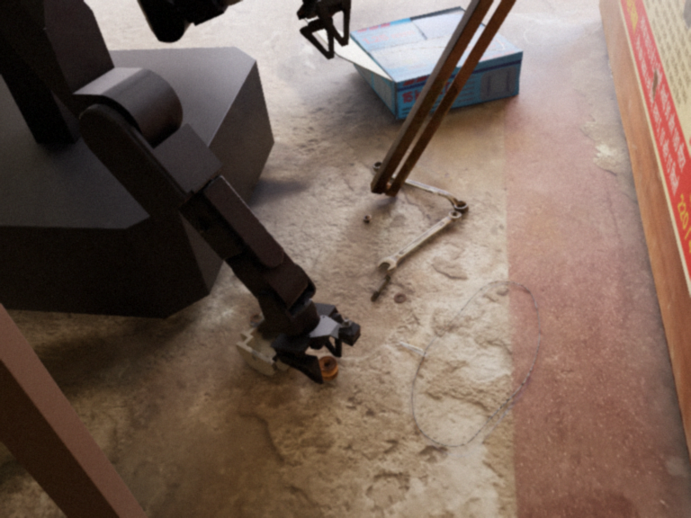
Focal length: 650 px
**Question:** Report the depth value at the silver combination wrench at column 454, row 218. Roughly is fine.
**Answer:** 4 ft

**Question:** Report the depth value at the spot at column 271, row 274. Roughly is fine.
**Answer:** 3 ft

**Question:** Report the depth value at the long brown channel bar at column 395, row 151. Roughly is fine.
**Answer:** 4 ft

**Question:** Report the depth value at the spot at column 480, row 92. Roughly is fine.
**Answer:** 5 ft

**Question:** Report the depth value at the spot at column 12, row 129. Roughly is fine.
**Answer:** 4 ft

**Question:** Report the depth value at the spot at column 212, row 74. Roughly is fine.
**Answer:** 4 ft

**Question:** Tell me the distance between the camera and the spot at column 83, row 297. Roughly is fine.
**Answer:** 4 ft

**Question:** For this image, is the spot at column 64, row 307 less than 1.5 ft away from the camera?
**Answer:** No

